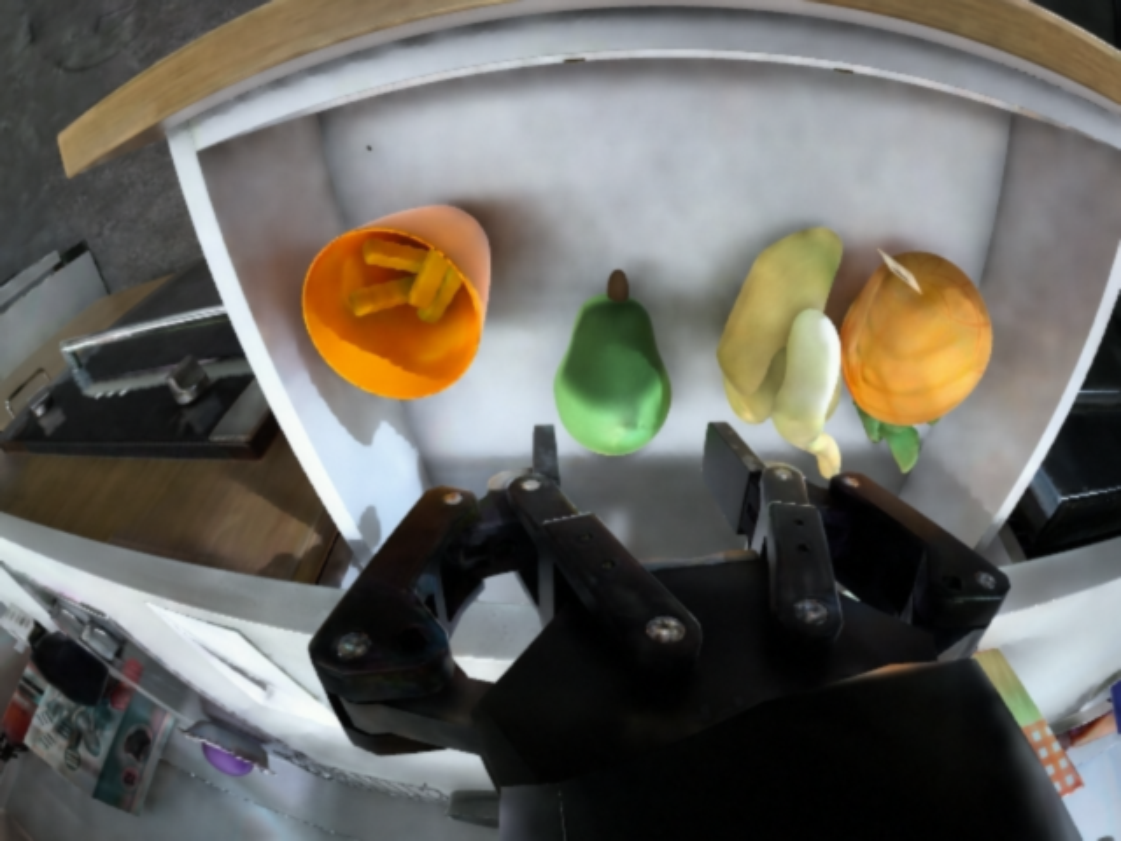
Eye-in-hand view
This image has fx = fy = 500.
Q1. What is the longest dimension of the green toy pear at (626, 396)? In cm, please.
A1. Approx. 7.4 cm.

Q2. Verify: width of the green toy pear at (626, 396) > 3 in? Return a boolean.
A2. False

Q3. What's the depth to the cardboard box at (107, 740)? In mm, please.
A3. Approx. 490 mm.

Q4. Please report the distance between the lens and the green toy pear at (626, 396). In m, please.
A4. Approx. 0.219 m.

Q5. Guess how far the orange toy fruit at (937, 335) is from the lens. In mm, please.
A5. Approx. 173 mm.

